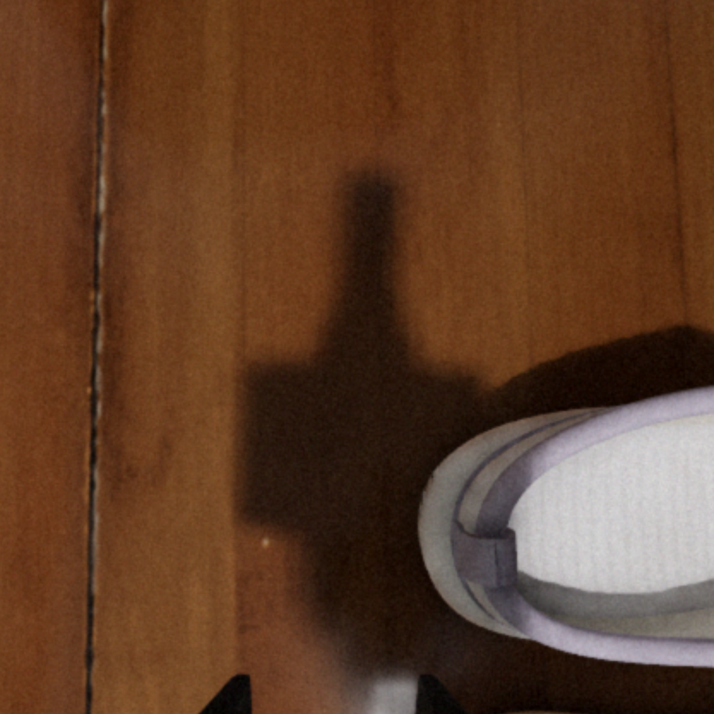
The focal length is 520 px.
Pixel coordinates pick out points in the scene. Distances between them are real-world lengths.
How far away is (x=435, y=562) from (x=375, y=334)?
106 mm

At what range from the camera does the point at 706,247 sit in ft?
0.802

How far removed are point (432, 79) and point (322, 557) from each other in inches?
8.96

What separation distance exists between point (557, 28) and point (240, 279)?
18.9 cm

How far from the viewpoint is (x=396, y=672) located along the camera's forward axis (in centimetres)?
20.2

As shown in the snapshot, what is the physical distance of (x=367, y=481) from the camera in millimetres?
224

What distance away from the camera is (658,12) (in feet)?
0.902

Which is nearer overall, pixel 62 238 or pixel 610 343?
pixel 610 343

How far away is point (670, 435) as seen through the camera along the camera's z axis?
0.175 m

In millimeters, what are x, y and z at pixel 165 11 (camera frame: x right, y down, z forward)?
(-93, -160, 289)

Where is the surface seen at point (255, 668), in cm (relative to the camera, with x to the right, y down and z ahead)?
(-4.4, 13.8, 20.5)

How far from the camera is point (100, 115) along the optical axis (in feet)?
0.906

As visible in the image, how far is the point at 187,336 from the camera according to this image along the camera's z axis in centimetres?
24.6

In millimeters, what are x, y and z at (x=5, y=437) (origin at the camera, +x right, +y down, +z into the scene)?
(-162, 41, 238)

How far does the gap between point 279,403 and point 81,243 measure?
12.2cm

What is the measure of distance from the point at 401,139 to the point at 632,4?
0.125 meters

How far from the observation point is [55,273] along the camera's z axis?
0.257 metres

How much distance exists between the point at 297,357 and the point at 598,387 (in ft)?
0.444

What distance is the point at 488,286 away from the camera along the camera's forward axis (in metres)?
0.245

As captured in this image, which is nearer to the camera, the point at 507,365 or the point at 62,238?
the point at 507,365
